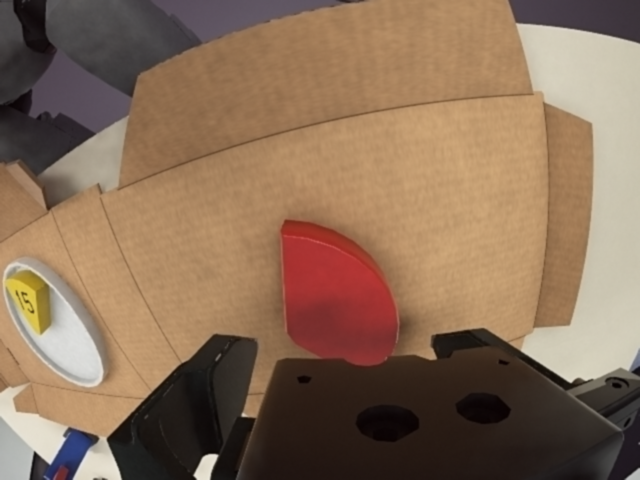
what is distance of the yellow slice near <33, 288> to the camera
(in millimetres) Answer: ~124 millimetres.
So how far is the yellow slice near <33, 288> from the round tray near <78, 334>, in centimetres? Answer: ~4.9 centimetres.
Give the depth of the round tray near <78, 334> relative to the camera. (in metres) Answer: ~0.155 metres.
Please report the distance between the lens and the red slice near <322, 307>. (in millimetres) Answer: ~123 millimetres.
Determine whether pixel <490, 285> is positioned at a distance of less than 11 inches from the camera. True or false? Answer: True.
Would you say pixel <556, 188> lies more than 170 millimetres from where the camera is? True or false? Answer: False.
